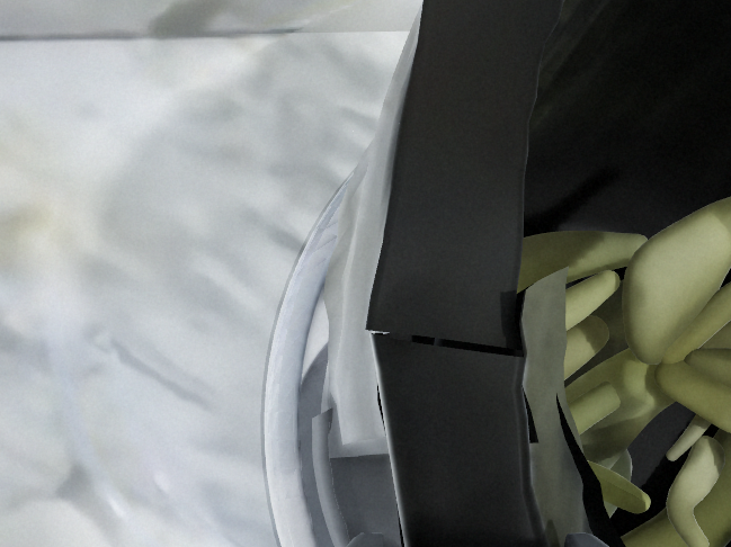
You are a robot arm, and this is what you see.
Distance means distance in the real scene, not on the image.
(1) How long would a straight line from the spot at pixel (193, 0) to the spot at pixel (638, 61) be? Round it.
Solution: The distance from the spot at pixel (193, 0) to the spot at pixel (638, 61) is 31 cm.
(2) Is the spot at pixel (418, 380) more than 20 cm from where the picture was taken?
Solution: Nope
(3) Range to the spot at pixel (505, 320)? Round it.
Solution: The picture puts the spot at pixel (505, 320) at a depth of 10 cm.
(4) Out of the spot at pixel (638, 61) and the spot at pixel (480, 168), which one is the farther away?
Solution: For the spot at pixel (638, 61) versus the spot at pixel (480, 168), the deeper object is the spot at pixel (638, 61).
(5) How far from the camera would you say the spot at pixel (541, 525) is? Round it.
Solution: The spot at pixel (541, 525) lies at roughly 9 cm from the camera.
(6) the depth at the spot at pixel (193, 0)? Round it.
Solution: From where the picture was taken, the spot at pixel (193, 0) is about 51 cm away.
